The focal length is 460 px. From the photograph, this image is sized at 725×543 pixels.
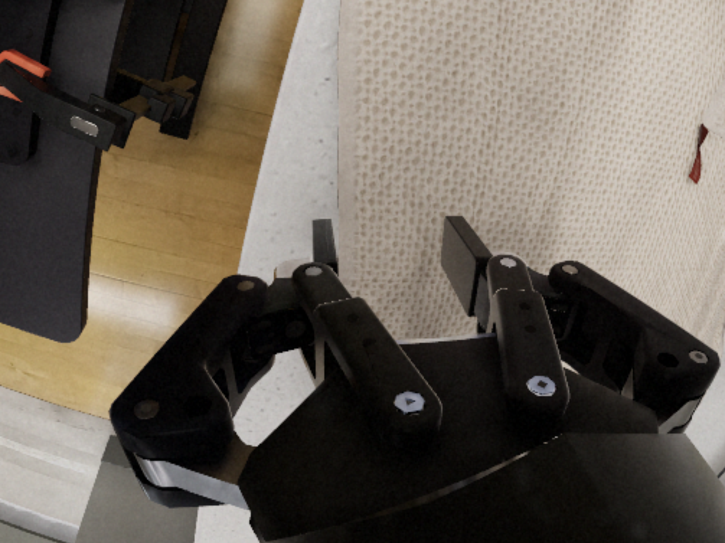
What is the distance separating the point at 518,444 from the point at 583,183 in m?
0.180

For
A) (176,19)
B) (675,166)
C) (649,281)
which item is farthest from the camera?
(176,19)

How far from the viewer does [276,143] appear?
0.191 m

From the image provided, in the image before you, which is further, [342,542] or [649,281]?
[649,281]

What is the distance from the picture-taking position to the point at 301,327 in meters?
0.124

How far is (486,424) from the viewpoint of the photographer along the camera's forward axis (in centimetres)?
8.0

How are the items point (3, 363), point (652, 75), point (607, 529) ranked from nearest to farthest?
point (607, 529)
point (652, 75)
point (3, 363)

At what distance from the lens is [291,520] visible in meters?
0.062

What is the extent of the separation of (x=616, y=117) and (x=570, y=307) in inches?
5.24

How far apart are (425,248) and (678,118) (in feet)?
0.534

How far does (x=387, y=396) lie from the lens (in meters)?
0.078

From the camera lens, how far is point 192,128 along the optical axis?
974mm

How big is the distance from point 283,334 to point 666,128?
0.226 m

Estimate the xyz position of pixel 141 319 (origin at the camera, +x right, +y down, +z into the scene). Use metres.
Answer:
(-0.621, 0.142, 1.197)

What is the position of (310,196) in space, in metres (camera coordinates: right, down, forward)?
(-0.023, -0.034, 0.205)

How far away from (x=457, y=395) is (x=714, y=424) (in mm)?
479

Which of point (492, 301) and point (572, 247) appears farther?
point (572, 247)

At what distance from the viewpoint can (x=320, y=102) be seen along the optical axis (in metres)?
0.185

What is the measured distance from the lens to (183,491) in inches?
3.22

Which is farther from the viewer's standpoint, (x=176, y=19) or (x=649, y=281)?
(x=176, y=19)

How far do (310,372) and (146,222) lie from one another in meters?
1.092

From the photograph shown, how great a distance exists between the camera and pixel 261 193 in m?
0.201

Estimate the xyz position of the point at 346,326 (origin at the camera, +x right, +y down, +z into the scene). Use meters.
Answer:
(-0.003, 0.011, 0.096)
